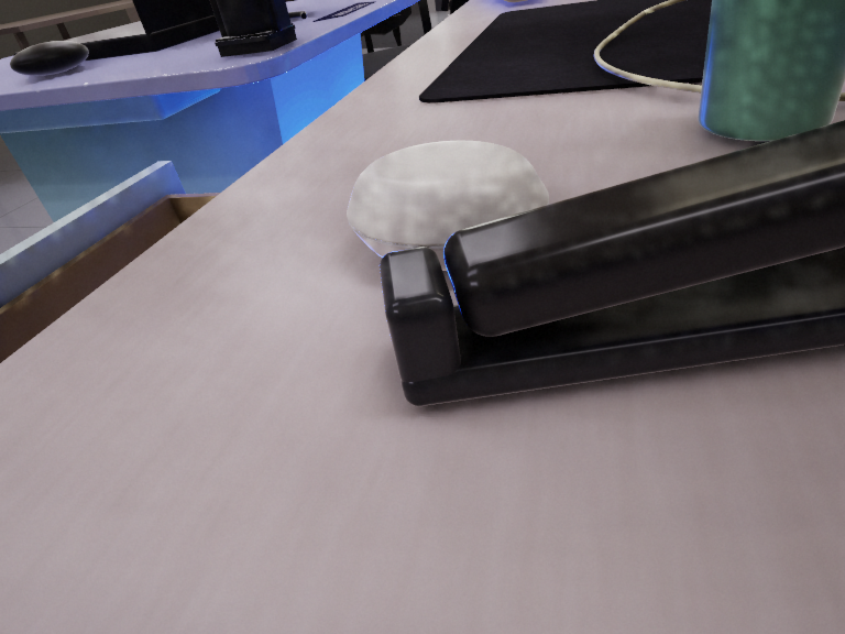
the mouse seen at (73,54), width
0.038 m
Can you see whether the mouse seen at (73,54) or the off-white cable seen at (659,6) is farther from the camera?
the mouse
How far off is the stapler seen at (564,283) from whoever took this picture?
0.086 m
